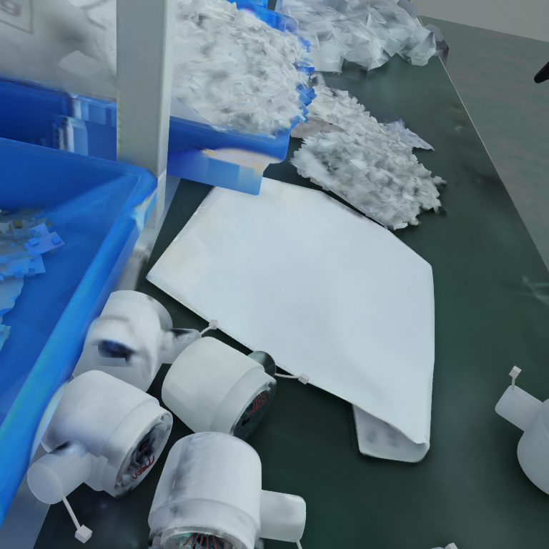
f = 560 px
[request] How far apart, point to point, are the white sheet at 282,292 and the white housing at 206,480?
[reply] 22.8cm
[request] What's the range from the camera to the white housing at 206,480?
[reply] 28.6cm
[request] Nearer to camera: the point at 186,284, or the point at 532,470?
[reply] the point at 532,470
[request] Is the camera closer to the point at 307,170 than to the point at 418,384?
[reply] no
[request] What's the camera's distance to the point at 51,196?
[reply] 47.6cm
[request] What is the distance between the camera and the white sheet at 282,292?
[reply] 49.2cm
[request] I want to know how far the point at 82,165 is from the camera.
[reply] 46.1cm
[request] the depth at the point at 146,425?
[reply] 30.8cm
